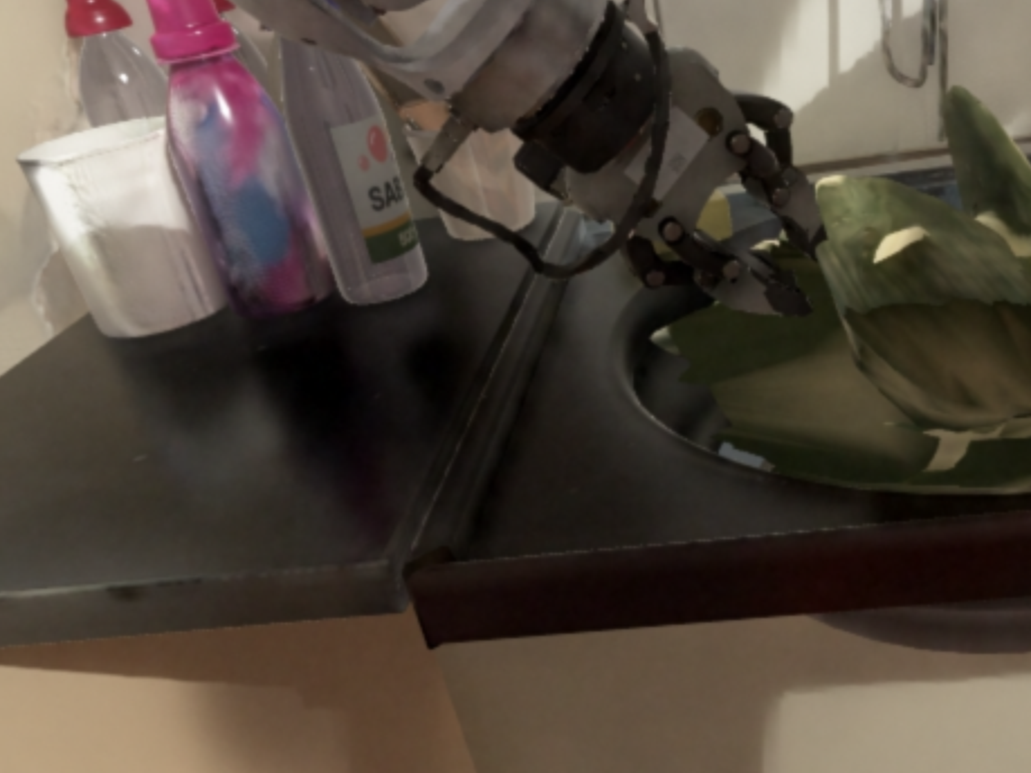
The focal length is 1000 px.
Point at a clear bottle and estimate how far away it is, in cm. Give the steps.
Position in the image: (351, 228)
Endpoints: (303, 178), (392, 149)
Span in pixels = sqrt((392 - 303)^2 + (178 - 149)^2) = 94 px
True span: about 6.4 cm
Distance = focal length * true span / span in pixels = 1000 * 6.4 / 94 = 68.1 cm
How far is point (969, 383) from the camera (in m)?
0.435
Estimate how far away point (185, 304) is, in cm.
74.5
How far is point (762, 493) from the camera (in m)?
0.483
